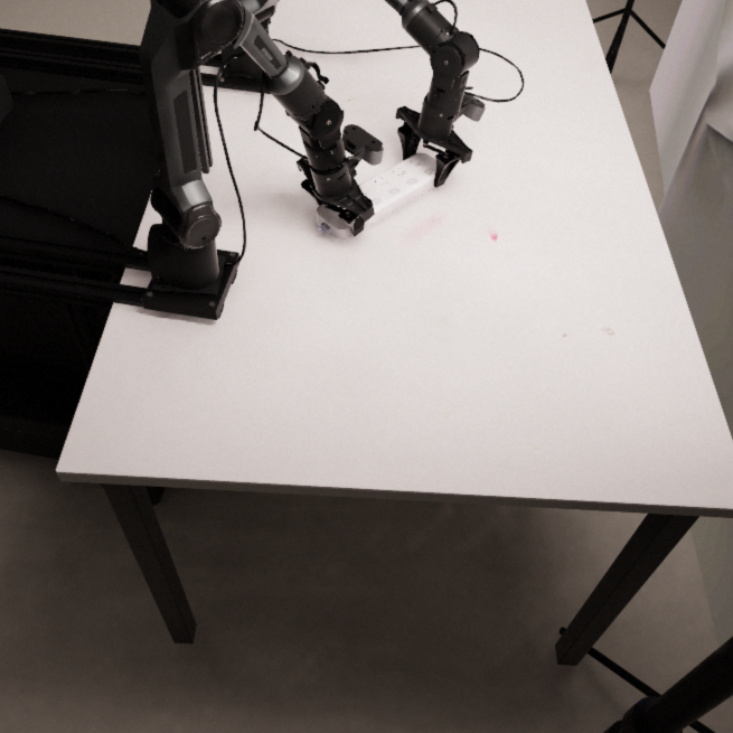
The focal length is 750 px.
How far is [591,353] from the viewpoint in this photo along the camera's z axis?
43.21 inches

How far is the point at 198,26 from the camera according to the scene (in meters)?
0.774

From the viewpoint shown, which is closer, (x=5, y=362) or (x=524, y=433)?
(x=524, y=433)

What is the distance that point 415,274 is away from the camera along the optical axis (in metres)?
1.178

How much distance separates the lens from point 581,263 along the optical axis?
1208 mm

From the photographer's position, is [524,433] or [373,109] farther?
[373,109]

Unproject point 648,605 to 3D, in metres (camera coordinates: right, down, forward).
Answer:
(0.599, 0.503, 1.657)

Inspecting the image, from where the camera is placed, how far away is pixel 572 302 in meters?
1.155

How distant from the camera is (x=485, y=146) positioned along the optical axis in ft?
4.547

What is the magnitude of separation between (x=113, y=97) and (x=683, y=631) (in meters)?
1.600

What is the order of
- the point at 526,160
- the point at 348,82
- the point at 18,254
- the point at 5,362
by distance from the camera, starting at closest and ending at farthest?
the point at 18,254, the point at 526,160, the point at 348,82, the point at 5,362

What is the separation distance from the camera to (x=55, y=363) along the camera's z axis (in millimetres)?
1568

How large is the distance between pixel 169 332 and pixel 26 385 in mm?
704

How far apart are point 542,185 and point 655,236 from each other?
212mm

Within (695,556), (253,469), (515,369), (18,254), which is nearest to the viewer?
(253,469)

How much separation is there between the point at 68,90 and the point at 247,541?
1.027 meters

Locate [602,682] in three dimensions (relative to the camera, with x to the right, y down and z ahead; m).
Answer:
(0.469, 0.621, 1.562)

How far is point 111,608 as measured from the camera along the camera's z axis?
160.2 centimetres

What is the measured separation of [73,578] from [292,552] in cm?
46.8

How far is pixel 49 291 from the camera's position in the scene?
111.9 cm

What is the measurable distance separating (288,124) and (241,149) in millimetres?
115

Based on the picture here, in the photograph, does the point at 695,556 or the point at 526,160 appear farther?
the point at 695,556

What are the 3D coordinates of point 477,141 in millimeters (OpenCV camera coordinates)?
(210, -427, 1393)
